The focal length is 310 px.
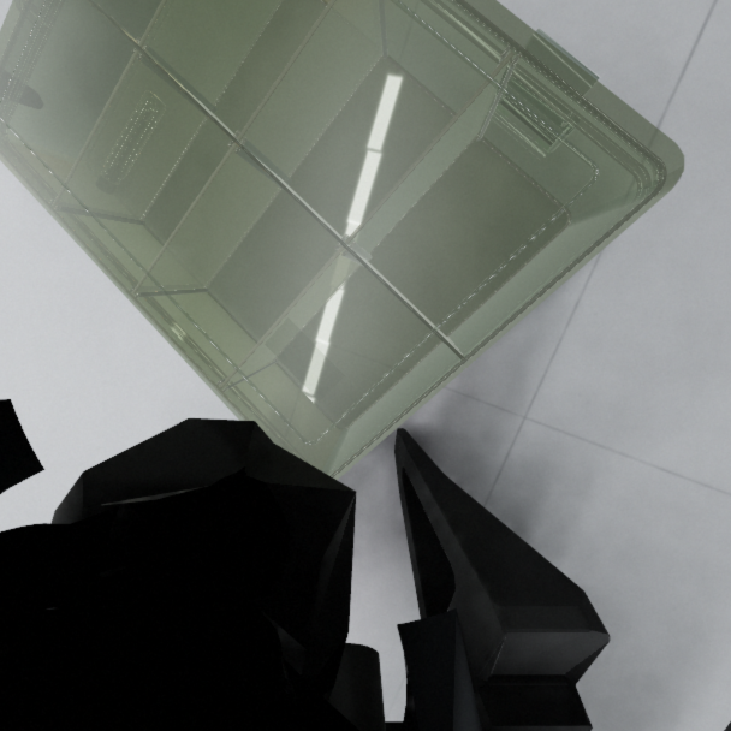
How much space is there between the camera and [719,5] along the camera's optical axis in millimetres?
96

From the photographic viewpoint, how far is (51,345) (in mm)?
163

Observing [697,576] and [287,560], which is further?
[697,576]

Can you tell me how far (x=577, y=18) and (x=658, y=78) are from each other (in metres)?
0.033

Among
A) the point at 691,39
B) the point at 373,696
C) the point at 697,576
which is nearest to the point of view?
the point at 373,696

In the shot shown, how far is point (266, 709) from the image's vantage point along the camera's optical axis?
0.61 inches

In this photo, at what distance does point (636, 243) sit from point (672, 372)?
4.7 cm

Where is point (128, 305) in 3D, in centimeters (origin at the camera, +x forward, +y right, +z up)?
(15.0, -12.9, 3.4)

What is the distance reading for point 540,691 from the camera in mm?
75

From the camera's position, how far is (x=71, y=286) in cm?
15.2

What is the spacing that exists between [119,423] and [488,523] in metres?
0.189

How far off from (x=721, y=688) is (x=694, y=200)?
0.592ft

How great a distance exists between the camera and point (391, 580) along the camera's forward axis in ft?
0.534

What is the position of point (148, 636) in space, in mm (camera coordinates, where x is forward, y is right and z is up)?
(22, -15, -18)

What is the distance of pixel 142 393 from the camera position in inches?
6.33

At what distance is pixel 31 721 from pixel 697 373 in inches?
6.62

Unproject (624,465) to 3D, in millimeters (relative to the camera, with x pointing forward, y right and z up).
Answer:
(135, 94, -34)

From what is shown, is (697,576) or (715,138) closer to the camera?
(715,138)

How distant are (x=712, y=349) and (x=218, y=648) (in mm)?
163

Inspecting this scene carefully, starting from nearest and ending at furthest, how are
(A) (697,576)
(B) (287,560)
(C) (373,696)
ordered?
1. (B) (287,560)
2. (C) (373,696)
3. (A) (697,576)

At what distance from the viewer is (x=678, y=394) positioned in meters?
0.126

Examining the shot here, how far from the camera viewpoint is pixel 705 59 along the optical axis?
0.100 m

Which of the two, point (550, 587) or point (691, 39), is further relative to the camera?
point (691, 39)
